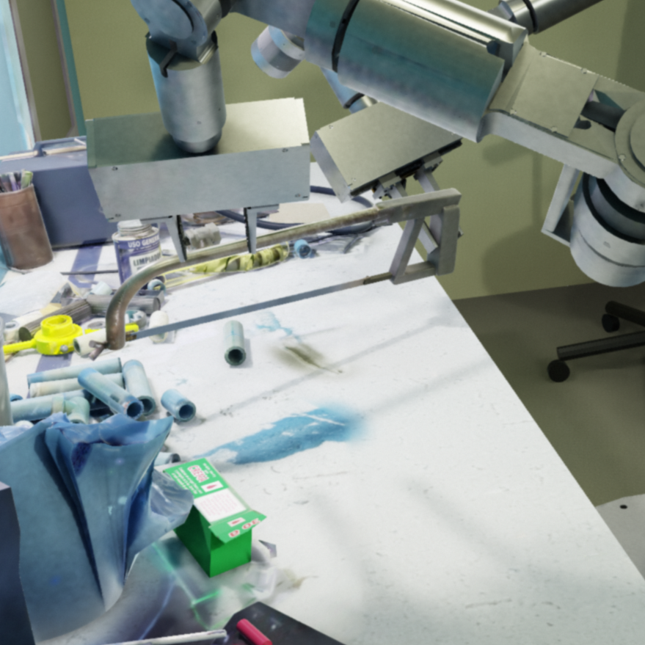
In this picture, how far from the camera is the grey hacksaw seen at <434, 206>?
Options: 559 millimeters | 1139 millimeters
Answer: 1139 millimeters
Need to know the nearer one: point <67, 176> or the short blue tube seen at <171, 403>.
Options: the short blue tube seen at <171, 403> | point <67, 176>
Answer: the short blue tube seen at <171, 403>
Determine whether point <418, 174> is positioned farther from the camera than point <632, 583>.
Options: Yes | No
Answer: Yes
How far from the camera would you say point <257, 73> is?
Options: 466 millimeters | 1597 millimeters | 863 millimeters | 2956 millimeters
Answer: 2956 millimeters
Is the distance from the camera to point <569, 81> smaller than the distance from the camera to point <219, 390>?
Options: No | Yes
Answer: Yes
